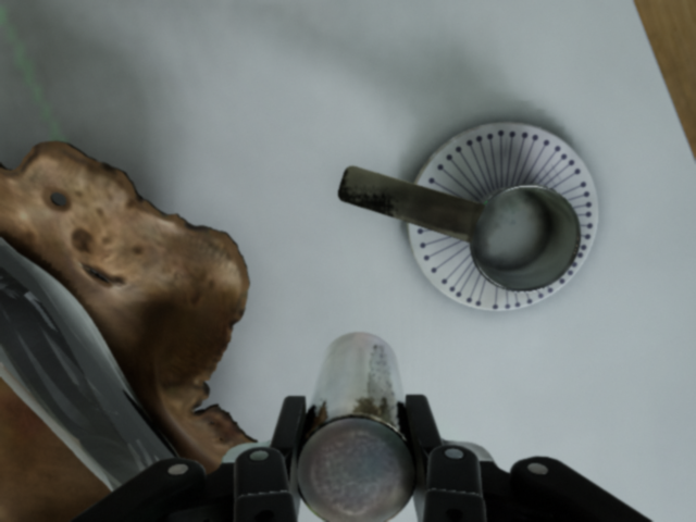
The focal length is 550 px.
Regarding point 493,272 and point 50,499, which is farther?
point 50,499

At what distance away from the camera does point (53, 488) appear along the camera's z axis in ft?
1.115

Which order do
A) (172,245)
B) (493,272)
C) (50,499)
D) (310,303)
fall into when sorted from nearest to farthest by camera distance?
(172,245), (493,272), (310,303), (50,499)

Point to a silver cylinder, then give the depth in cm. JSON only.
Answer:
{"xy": [339, 457], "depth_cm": 14.8}

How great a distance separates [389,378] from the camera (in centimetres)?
18.3

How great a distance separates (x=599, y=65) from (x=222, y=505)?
27.9 cm

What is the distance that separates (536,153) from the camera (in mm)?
291

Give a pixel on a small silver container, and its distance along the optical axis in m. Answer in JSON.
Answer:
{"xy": [494, 228], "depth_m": 0.299}

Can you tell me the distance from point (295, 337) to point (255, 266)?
0.048 m

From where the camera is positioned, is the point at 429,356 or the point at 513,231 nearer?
the point at 513,231

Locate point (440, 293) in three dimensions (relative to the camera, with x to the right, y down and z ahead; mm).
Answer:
(54, 19, 318)

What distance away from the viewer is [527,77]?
0.956ft

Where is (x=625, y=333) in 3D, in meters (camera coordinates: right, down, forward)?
(0.162, 0.042, 0.321)

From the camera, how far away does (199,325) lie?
0.282 m

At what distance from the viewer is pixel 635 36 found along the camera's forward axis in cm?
28.6

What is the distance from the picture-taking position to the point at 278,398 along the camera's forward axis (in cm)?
33.4

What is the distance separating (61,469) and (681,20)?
1.128m

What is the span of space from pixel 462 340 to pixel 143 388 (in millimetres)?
187

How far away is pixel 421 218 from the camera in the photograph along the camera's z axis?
0.266m
